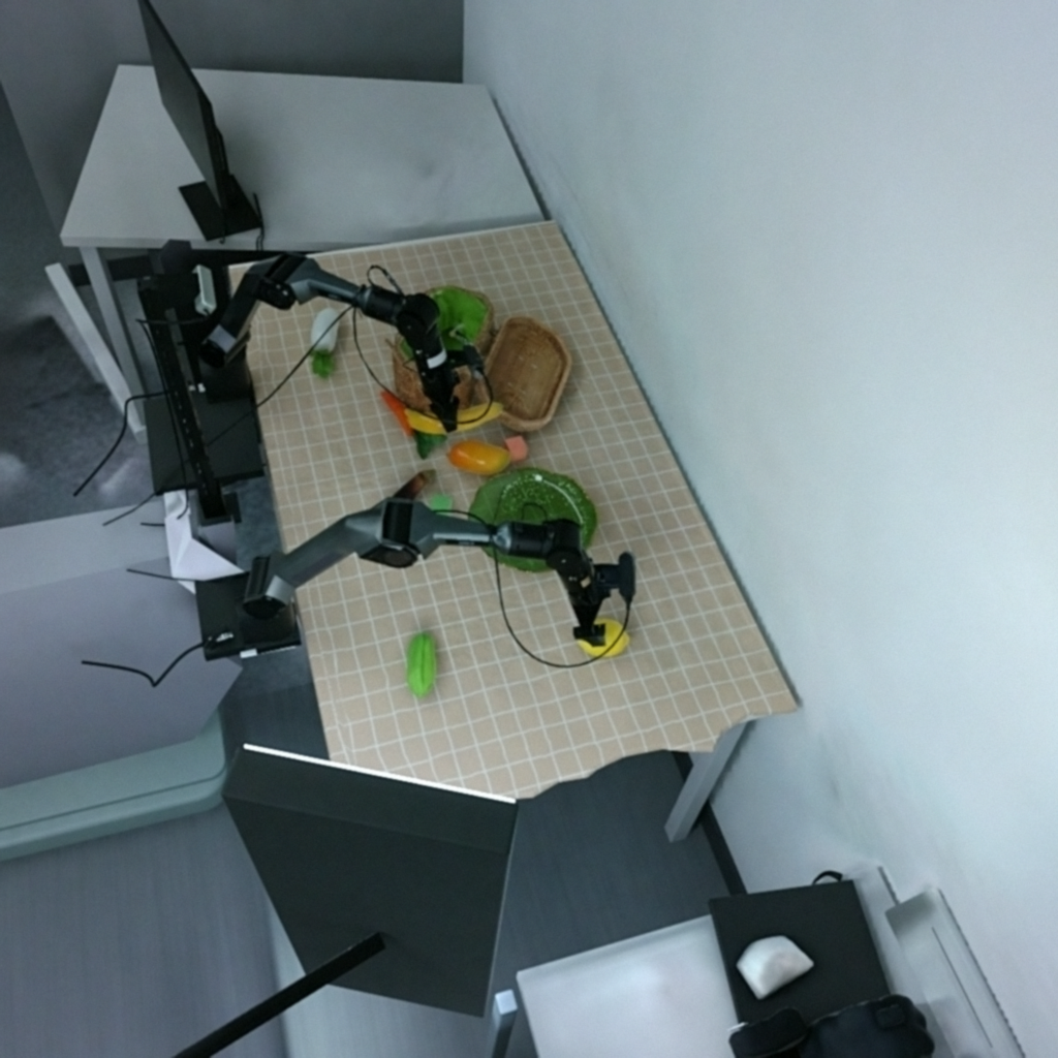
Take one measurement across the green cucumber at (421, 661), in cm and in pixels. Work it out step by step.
Real size ≈ 11.4 cm
Edges: (421, 633), (421, 697)
Apparent size = 697 - 633 = 64 px
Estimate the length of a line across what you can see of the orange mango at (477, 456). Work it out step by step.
Real size ≈ 11.6 cm
Edges: (450, 449), (507, 465)
Apparent size = sqrt((507 - 450)^2 + (465 - 449)^2) = 59 px
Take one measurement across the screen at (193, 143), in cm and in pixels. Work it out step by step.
Real size ≈ 55.6 cm
Edges: (141, 18), (232, 235)
Apparent size = sqrt((232 - 141)^2 + (235 - 18)^2) = 235 px
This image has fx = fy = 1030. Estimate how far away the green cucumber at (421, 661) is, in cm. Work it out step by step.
Distance = focal length * real size / apparent size = 1030 * 11.4 / 64 = 183.5 cm
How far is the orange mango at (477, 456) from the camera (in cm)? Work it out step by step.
Distance = focal length * real size / apparent size = 1030 * 11.6 / 59 = 202.5 cm
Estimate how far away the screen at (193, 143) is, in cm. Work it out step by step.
Distance = focal length * real size / apparent size = 1030 * 55.6 / 235 = 243.7 cm
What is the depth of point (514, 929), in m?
2.26
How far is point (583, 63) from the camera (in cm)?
221.5
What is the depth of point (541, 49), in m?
2.45
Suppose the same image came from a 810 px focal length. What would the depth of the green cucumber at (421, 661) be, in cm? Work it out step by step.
Distance = focal length * real size / apparent size = 810 * 11.4 / 64 = 144.3 cm
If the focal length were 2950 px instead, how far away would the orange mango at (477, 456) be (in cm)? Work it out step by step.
Distance = focal length * real size / apparent size = 2950 * 11.6 / 59 = 580.0 cm
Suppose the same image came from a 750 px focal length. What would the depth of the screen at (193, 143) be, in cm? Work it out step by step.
Distance = focal length * real size / apparent size = 750 * 55.6 / 235 = 177.4 cm
